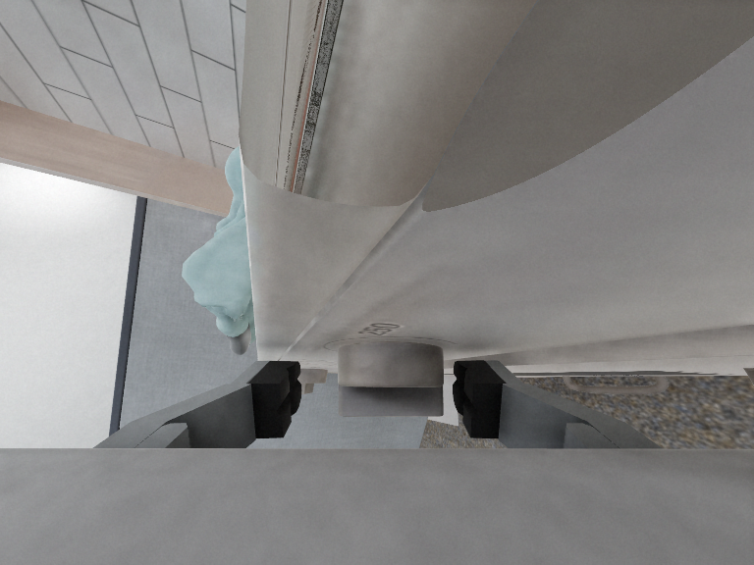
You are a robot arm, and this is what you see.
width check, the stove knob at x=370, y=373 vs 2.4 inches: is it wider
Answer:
no
